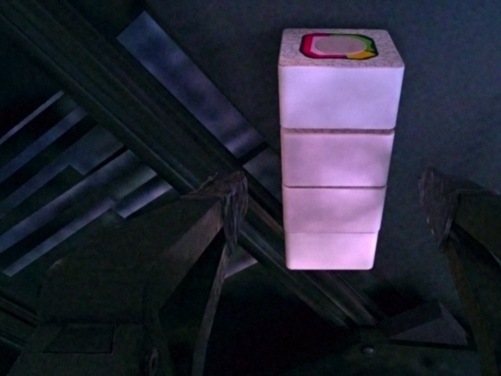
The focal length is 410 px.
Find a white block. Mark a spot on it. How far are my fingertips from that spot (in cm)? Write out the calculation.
Where the fingertips would meet: at (333, 175), depth ≈ 14.9 cm
White block: at (362, 66), depth ≈ 12.0 cm
Forward = object depth - fingertip depth = 12.0 - 14.9 = -2.9 cm
Right of the fingertips ≈ 0.7 cm
Down from the fingertips ≈ -3.1 cm
Total distance = √(forward² + right² + down²) = √((-2.9)² + 0.7² + (-3.1)²) = 4.3 cm
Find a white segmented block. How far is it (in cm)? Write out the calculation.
Pixel: (310, 215)
Edges: (283, 207), (382, 208)
Size in pixels = √((382 - 283)² + (208 - 207)²) = 99 px
Real size ≈ 3.7 cm
Distance from the camera = focal length × real size / size in pixels = 410 × 3.7 / 99 = 15.3 cm
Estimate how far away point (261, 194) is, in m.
0.191
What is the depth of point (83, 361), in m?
0.069
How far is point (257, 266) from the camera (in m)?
0.230
